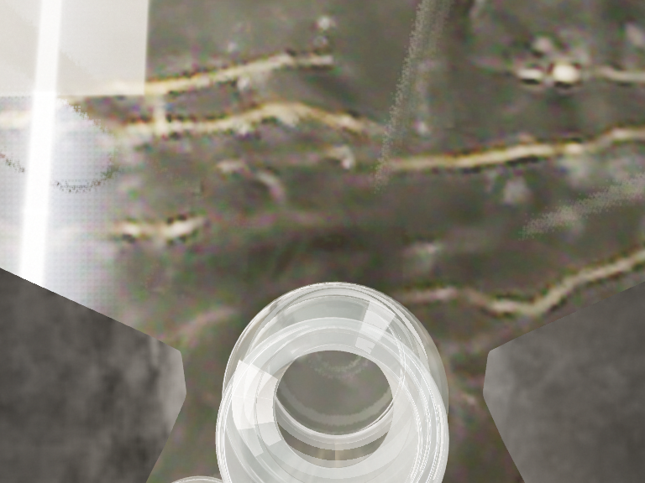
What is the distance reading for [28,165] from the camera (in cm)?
15.7

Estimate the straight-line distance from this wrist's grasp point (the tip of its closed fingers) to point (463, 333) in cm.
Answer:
5.6

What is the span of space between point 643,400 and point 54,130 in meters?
0.170

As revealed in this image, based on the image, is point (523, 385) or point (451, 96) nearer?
point (523, 385)

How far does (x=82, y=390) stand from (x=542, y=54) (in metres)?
0.158

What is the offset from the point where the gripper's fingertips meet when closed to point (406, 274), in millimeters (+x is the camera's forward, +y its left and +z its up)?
(42, -23, 18)

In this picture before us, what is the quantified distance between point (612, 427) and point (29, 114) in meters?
0.177

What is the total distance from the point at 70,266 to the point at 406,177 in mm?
108

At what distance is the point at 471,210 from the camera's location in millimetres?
149

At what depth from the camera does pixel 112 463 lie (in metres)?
0.074

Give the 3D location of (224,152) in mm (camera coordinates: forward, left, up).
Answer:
(155, 31, 28)

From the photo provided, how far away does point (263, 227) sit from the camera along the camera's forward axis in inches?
5.94

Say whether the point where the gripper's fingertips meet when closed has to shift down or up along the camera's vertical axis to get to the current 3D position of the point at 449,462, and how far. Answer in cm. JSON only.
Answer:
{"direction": "down", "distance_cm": 3.6}

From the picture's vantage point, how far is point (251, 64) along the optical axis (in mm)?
158

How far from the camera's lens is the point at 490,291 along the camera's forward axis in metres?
0.145

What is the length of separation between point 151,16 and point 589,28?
0.143 metres

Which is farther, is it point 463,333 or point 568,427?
point 463,333

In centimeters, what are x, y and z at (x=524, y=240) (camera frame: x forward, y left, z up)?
(14.7, -6.2, 0.0)

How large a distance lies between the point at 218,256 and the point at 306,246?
0.027m

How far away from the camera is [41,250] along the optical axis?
0.153 meters

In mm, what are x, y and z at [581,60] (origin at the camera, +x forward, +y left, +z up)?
(154, -83, 58)

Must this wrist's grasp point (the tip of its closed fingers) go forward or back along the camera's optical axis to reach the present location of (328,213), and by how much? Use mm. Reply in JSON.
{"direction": "forward", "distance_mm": 46}

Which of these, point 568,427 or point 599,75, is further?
point 599,75

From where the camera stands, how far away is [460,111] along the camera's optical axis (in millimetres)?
153

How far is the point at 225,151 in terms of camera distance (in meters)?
0.155
